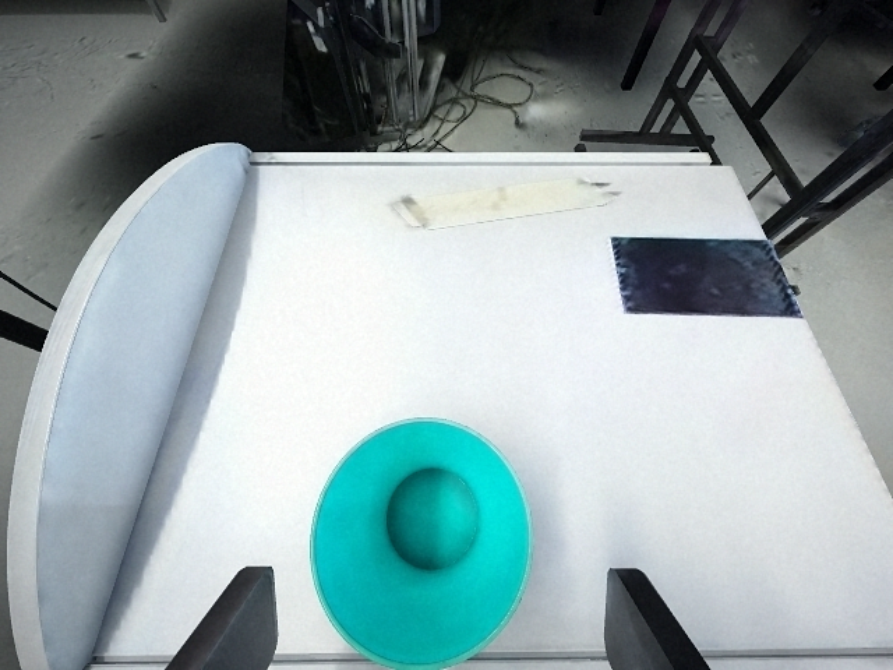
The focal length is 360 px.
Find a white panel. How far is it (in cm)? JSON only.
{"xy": [106, 303], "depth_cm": 12.7}
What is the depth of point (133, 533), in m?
0.136
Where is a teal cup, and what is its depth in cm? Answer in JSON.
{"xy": [431, 515], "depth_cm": 13.7}
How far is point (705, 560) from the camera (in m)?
0.134
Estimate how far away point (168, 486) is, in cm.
14.3
